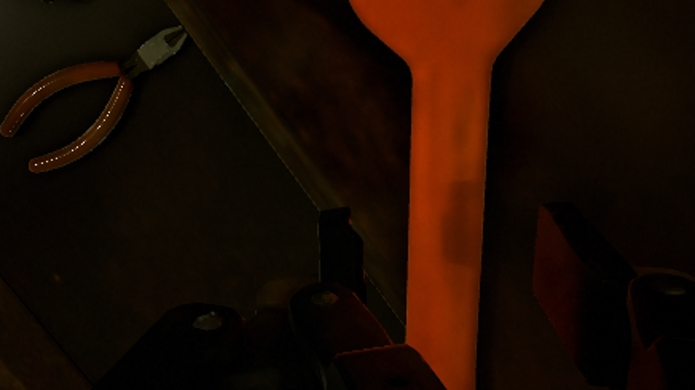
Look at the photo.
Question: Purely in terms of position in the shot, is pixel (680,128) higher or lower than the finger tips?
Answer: higher

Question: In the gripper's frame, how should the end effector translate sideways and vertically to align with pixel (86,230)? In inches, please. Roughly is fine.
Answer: left: 6 in / down: 5 in

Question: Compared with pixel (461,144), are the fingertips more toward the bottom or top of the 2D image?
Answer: bottom

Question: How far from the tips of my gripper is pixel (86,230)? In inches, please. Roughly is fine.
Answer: 14 in

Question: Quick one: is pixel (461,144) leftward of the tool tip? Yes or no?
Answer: no

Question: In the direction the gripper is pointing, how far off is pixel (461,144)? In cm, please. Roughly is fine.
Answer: 4 cm

